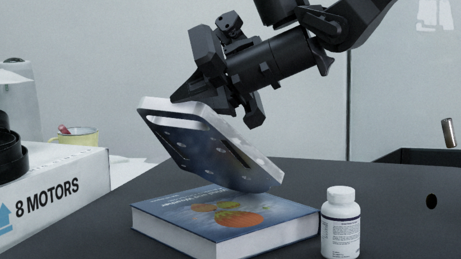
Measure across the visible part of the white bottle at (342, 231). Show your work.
Actual size ~ 5.6 cm
Edge pixels: (321, 231), (360, 231)
Size in the image = 360 - 321 = 39 px
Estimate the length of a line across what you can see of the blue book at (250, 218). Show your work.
Actual size ~ 24.3 cm
Edge pixels: (156, 241), (305, 205)
Size in the image = sqrt((305 - 156)**2 + (241 - 205)**2) = 153 px
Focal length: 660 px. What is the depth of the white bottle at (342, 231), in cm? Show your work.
Depth = focal length * actual size / size in the image = 660 * 5.6 / 39 = 94.8 cm
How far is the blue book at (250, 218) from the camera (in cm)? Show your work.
Depth = focal length * actual size / size in the image = 660 * 24.3 / 153 = 104.8 cm
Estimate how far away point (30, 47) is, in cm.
236.2
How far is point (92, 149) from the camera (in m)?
1.304
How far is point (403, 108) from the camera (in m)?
2.228
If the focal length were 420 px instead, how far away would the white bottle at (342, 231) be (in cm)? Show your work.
Depth = focal length * actual size / size in the image = 420 * 5.6 / 39 = 60.3 cm
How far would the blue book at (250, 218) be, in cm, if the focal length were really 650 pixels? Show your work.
Depth = focal length * actual size / size in the image = 650 * 24.3 / 153 = 103.2 cm
